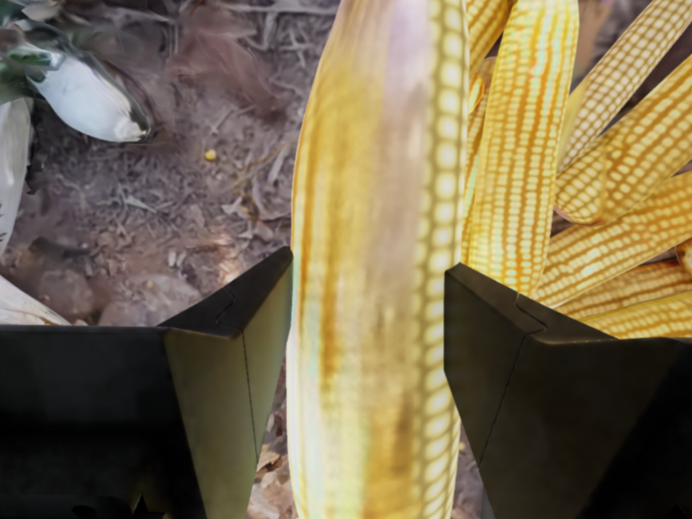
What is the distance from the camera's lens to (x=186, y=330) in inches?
1.61

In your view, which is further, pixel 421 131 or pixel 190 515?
pixel 421 131

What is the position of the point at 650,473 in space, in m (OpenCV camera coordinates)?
(0.037, 0.026, 0.046)

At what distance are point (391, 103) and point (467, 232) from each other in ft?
0.79

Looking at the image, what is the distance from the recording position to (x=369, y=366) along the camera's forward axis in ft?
0.29

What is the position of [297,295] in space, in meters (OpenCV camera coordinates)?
(-0.013, 0.010, 0.096)

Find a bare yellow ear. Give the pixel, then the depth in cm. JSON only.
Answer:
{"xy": [363, 274], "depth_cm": 8.4}

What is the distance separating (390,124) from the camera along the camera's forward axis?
0.08 meters

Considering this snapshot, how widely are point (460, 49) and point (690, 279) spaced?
36.5cm

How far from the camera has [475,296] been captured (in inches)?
3.04

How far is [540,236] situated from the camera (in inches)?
10.38

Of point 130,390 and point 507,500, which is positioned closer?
point 130,390

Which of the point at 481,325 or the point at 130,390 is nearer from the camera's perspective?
the point at 130,390

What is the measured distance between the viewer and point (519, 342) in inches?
2.51

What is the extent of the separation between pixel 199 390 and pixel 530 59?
11.17 inches

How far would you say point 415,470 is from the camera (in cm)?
9.5

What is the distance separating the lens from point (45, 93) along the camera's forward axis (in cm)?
30.7

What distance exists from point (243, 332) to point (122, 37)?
404 mm
